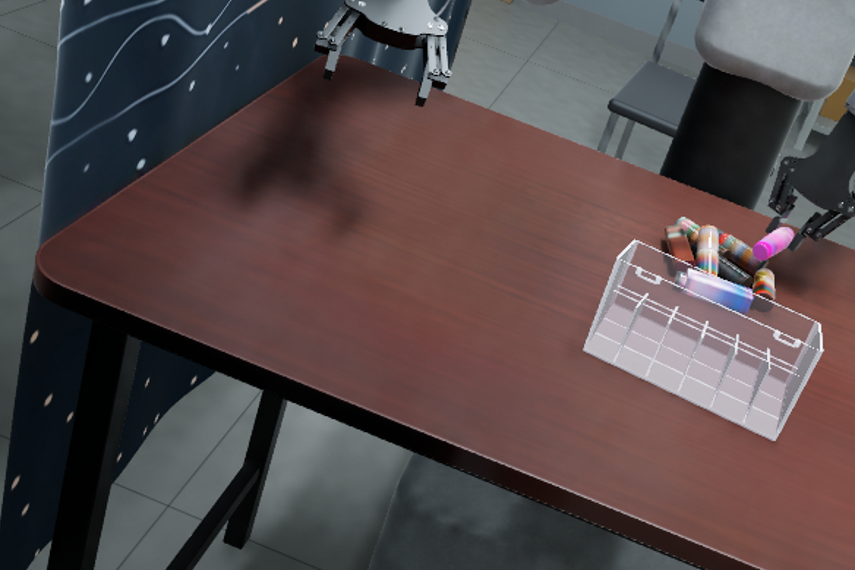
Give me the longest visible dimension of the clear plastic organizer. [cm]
17.4 centimetres

